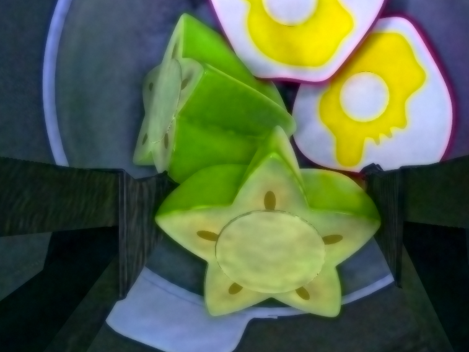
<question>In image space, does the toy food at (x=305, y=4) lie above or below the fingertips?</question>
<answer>above</answer>
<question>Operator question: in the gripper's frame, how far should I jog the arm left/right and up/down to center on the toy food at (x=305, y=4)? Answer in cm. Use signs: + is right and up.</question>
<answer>(0.9, 4.7)</answer>
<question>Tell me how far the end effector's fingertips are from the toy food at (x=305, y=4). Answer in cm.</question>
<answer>5.5</answer>
